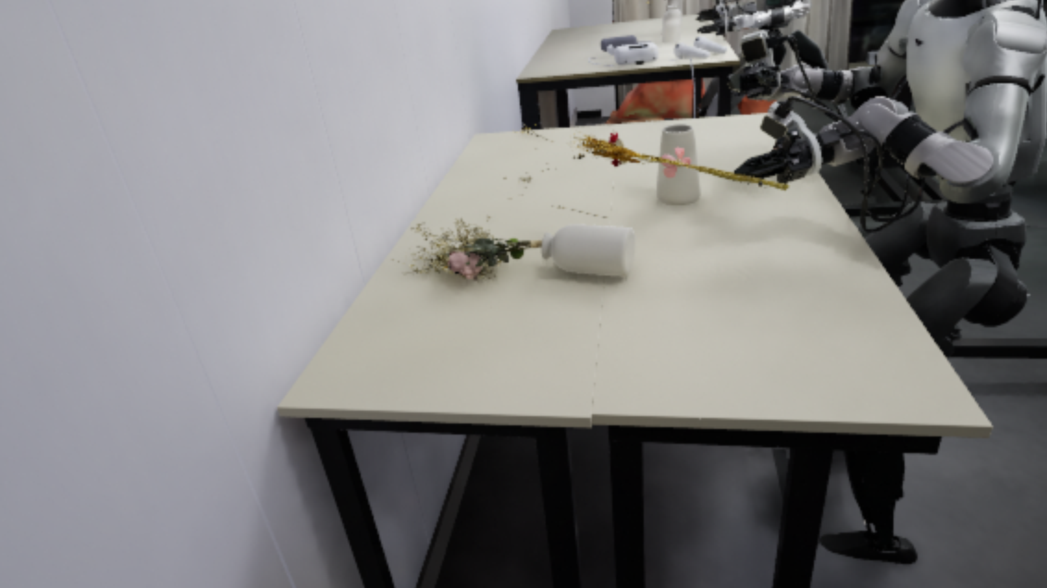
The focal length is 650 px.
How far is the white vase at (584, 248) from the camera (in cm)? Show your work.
Actual size ≈ 14.5 cm
Endpoints: (542, 245), (634, 252)
Size in pixels = √((634 − 542)² + (252 − 245)²) = 92 px
Distance = focal length × actual size ÷ size in pixels = 650 × 14.5 ÷ 92 = 102.4 cm
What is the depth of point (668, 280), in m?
0.989
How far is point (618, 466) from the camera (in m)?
0.806
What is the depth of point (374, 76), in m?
1.168
